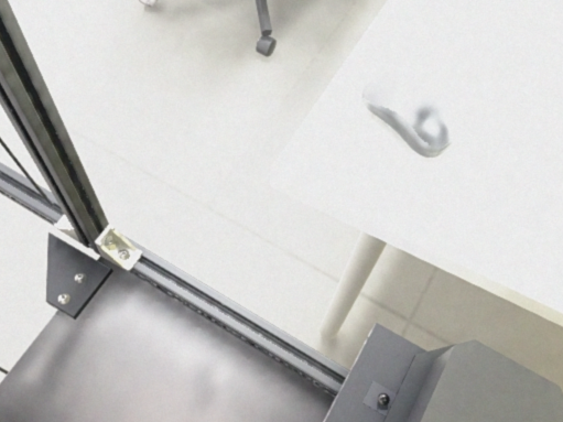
The distance between the lens and the point at (349,383) is 18 inches.
The point at (62,377) lies at roughly 19 inches from the camera.
The point at (405,398) sits 17 inches from the camera.
